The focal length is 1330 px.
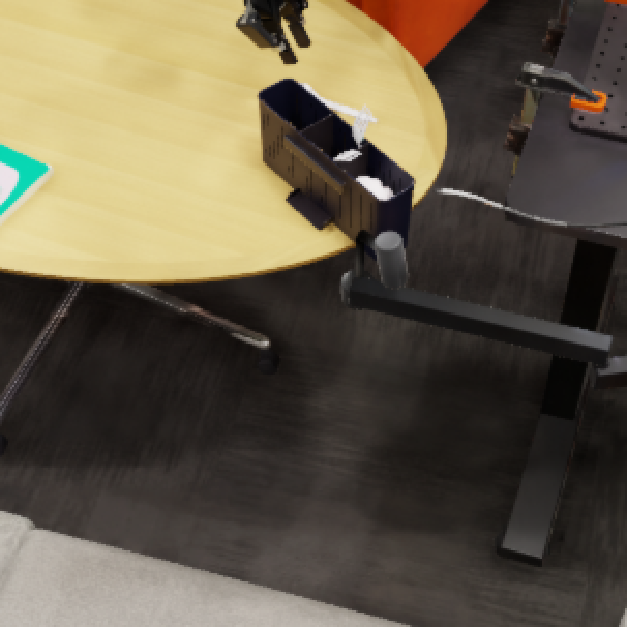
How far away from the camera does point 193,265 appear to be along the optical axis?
5.667 ft

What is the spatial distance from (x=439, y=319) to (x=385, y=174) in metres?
0.557

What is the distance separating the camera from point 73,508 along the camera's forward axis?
2.129 meters

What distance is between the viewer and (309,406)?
225.8 cm

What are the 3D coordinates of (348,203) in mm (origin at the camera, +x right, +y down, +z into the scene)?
(45, -139, 1709)

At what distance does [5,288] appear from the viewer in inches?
95.72

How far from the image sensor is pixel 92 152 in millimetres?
1868

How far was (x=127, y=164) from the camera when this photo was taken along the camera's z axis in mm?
1851

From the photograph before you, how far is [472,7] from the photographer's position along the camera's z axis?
8.634 feet

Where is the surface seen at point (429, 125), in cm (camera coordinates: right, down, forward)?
(16.4, -26.5, 189.8)

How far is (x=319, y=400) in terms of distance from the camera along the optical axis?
7.437ft

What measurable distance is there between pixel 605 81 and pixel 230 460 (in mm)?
909

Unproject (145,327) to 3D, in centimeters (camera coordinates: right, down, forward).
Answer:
(-29.6, 2.6, 237.1)

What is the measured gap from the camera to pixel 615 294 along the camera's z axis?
242.2 cm

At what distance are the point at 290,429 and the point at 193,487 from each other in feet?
0.636

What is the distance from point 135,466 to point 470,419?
1.852ft

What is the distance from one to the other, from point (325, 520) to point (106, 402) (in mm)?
438
